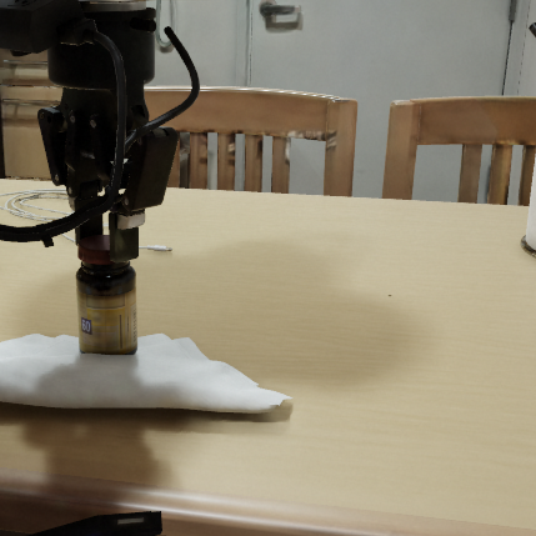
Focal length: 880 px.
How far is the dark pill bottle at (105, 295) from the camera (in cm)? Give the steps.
Physical span ~ 7.0 cm
Endpoints: (105, 264), (107, 354)
Apparent span = sqrt((107 - 105)**2 + (354 - 264)**2) = 90 px
Distance from the camera = focal length * physical span / apparent span = 880 * 7.0 / 90 = 68.4 cm
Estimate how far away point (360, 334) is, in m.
0.753
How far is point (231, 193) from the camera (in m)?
1.208
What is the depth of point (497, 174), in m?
1.361
